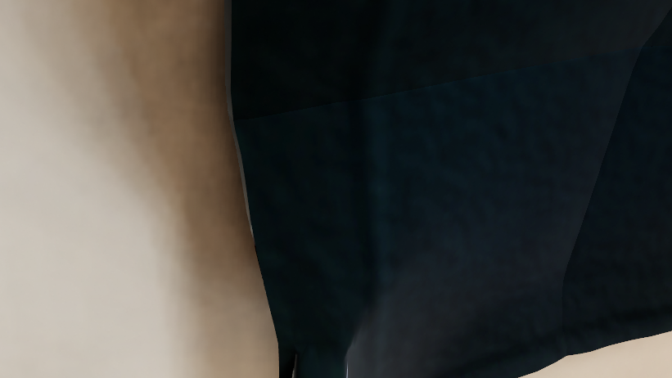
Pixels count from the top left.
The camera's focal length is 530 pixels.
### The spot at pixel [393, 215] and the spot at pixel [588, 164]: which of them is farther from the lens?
The spot at pixel [588, 164], it's more distant.

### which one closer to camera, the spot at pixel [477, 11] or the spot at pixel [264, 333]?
The spot at pixel [477, 11] is in front.

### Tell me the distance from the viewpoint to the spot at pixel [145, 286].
Estimated at 9.2 cm.

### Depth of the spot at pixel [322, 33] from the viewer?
Looks like 6.5 cm.

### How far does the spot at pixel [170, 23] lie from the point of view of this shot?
The depth is 7.5 cm.

